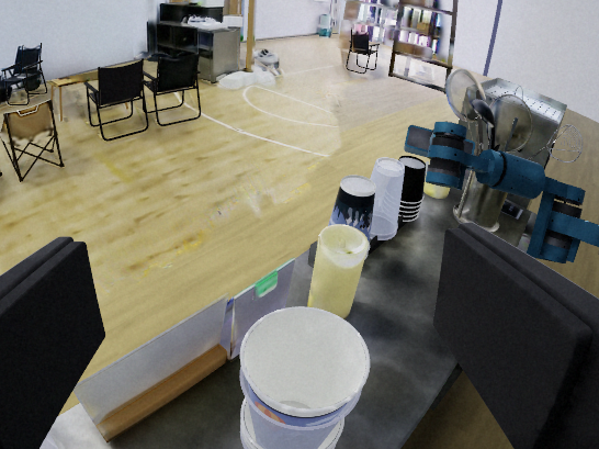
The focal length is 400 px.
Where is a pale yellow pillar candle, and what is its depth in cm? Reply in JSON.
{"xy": [332, 260], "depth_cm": 54.9}
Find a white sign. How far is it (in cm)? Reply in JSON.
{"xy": [168, 359], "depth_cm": 44.8}
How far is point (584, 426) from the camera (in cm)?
3.3
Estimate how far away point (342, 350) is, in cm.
29.6
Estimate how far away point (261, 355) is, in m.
0.303
